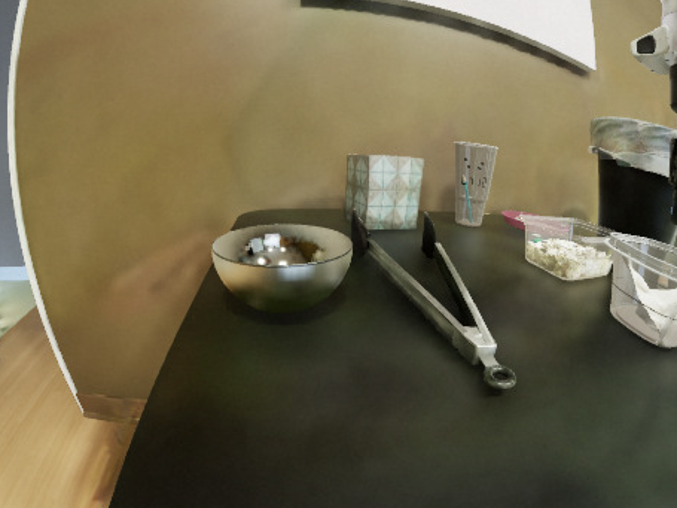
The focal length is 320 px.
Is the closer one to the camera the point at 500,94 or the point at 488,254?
the point at 488,254

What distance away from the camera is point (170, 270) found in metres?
0.73

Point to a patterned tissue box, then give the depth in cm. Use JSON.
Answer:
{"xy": [378, 197], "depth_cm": 54.9}

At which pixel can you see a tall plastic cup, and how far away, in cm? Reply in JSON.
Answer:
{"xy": [478, 179], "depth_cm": 60.5}

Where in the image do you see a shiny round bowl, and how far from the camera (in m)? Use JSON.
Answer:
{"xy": [308, 271], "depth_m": 0.227}

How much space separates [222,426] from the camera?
15.1 centimetres

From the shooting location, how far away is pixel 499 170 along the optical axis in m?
0.79

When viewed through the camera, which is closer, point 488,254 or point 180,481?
point 180,481

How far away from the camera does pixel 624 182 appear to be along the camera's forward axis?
1.447ft

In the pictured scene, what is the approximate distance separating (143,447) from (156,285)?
2.322 feet

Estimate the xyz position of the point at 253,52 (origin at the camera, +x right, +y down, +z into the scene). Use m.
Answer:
(-0.183, -0.447, 0.604)

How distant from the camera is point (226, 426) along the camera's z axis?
15.2 centimetres

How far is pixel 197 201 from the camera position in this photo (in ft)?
2.27

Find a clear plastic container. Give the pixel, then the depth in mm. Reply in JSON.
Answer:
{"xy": [671, 303], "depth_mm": 186}

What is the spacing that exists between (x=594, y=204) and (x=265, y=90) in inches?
44.07

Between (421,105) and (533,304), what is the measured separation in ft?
1.88

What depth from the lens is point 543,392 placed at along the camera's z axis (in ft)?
0.59

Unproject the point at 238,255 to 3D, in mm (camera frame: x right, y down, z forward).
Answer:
(-98, 1, 308)

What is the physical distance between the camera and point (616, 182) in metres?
0.46

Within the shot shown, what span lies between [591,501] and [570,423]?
0.197ft

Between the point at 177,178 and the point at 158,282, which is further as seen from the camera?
the point at 158,282

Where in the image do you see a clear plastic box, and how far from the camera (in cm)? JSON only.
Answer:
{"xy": [564, 240], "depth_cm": 36.2}
